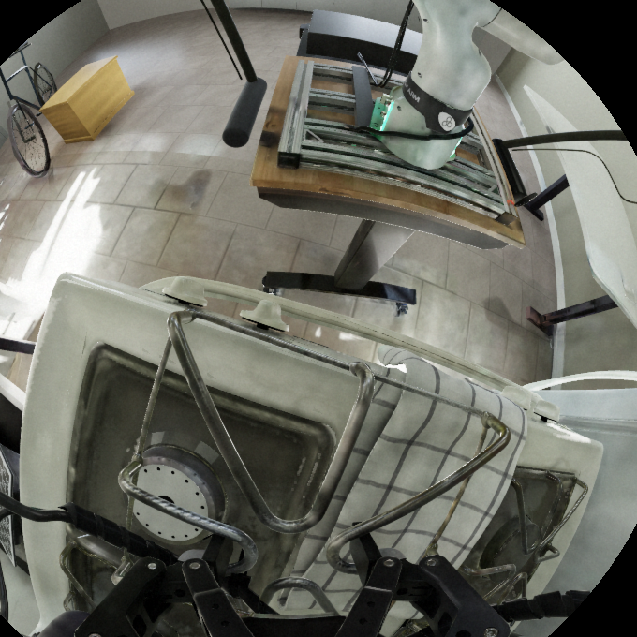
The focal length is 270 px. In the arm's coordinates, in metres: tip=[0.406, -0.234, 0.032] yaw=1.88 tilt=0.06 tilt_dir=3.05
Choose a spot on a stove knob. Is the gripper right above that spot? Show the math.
Stove knob: at (186, 294)
Where the gripper would land: (287, 484)
Error right in the image ≈ -0.097 m
Error up in the image ≈ 0.172 m
Image right, in the arm's axes = (cos(yaw), sin(yaw)) = (cos(1.88), sin(1.88)) = (-0.304, 0.953)
Image up, in the arm's axes = (-sin(yaw), cos(yaw)) = (-0.953, -0.304)
Move = error right * image right + error up * image up = -0.097 * (-0.304, 0.953) + 0.172 * (-0.953, -0.304) = (-0.134, -0.145) m
New position = tip + move = (0.406, -0.234) + (-0.134, -0.145) = (0.272, -0.379) m
Length of the move = sqrt((-0.134)^2 + (-0.145)^2) = 0.197 m
Lined up (within 0.02 m)? 0.197 >= 0.02, so no
